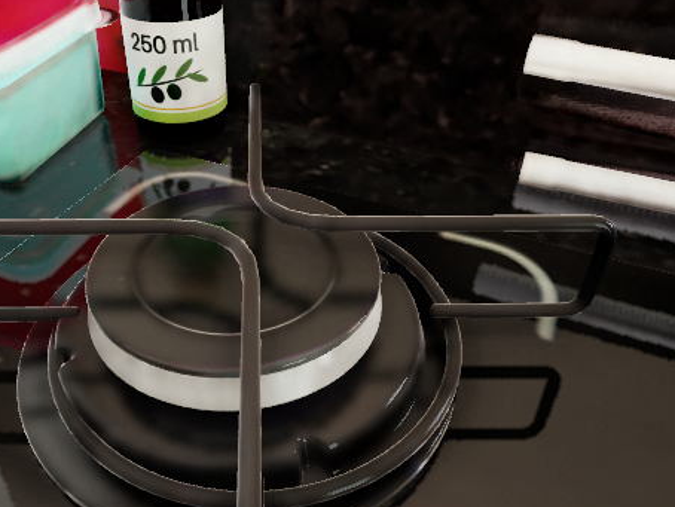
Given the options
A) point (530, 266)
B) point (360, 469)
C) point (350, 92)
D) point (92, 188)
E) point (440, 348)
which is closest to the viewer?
point (360, 469)

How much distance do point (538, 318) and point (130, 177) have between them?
0.629 feet

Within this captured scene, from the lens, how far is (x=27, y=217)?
274 millimetres

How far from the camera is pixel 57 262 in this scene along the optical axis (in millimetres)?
243

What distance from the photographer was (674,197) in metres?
0.29

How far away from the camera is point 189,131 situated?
32.6 cm

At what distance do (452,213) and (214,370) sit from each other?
0.542 ft

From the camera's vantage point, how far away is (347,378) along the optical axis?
0.610 feet

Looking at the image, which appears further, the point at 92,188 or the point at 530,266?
the point at 92,188

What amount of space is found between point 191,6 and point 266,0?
4.7 centimetres

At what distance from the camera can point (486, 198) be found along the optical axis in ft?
1.00

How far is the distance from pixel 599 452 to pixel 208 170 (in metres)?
0.20

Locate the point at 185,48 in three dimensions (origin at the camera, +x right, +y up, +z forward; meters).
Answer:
(-0.075, 0.101, 0.299)

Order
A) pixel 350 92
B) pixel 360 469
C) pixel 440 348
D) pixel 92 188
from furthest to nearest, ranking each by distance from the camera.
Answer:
1. pixel 350 92
2. pixel 92 188
3. pixel 440 348
4. pixel 360 469

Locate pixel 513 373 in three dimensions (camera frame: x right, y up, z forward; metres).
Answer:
(0.056, -0.038, 0.213)

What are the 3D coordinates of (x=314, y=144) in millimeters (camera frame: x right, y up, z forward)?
(-13, 59, 341)

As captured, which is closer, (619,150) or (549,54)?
(549,54)

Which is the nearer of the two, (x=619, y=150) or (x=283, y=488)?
(x=283, y=488)

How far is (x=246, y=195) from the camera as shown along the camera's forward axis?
0.23 meters

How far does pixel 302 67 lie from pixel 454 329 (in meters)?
0.19

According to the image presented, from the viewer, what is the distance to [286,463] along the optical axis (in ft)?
0.54

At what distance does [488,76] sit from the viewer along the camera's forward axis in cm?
30.4

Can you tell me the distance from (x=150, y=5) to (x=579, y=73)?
0.19m
